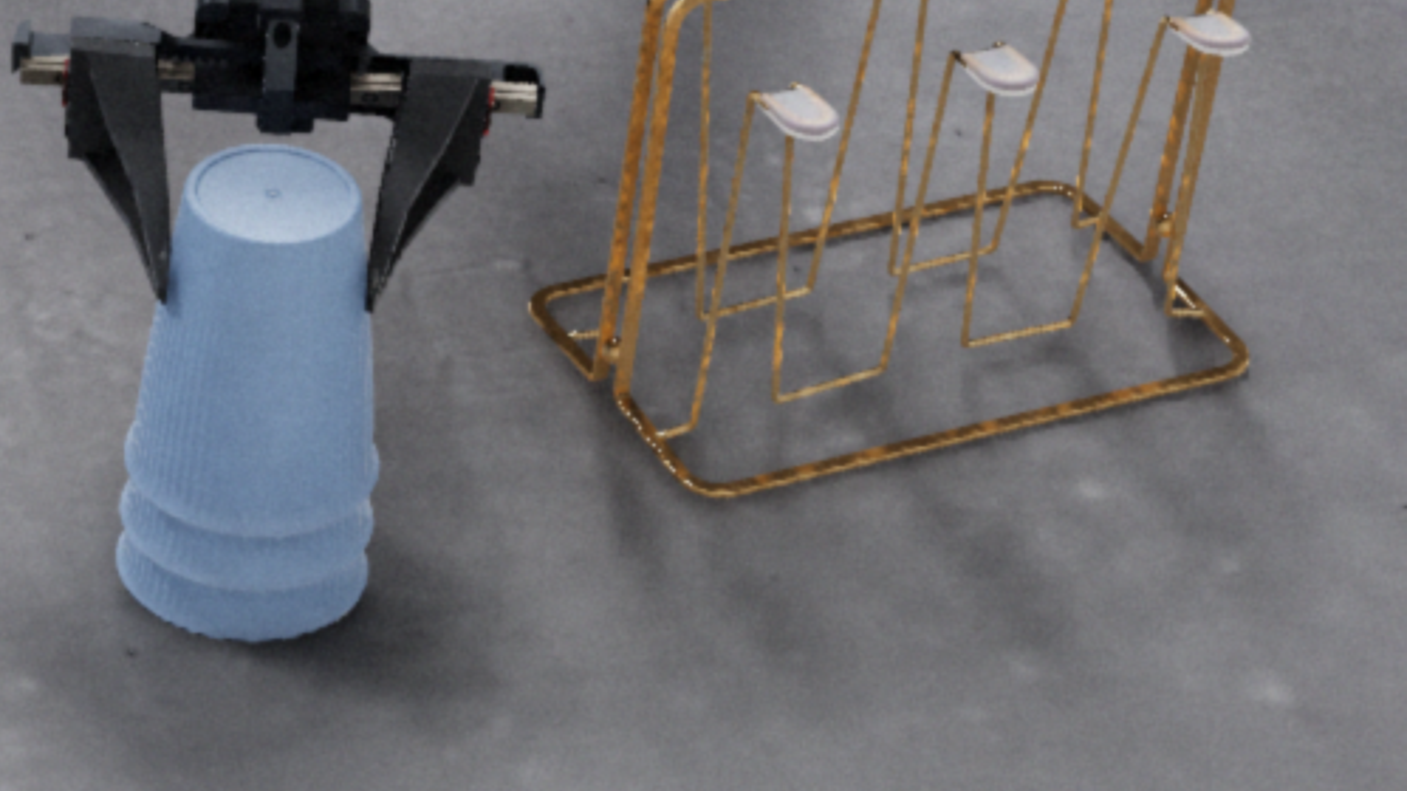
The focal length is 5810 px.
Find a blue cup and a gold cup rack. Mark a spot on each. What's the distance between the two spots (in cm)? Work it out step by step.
Blue cup: pixel (266, 467), depth ≈ 187.0 cm
Gold cup rack: pixel (792, 105), depth ≈ 192.4 cm
Gap in the image plane ≈ 21.1 cm
Depth gap = 192.4 - 187.0 = 5.4 cm
Straight-line distance = √(gap in the image plane² + depth gap²) = √(21.1² + 5.4²) = 21.8 cm
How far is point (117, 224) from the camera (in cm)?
209.7
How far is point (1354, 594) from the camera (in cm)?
197.7
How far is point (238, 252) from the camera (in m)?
1.831
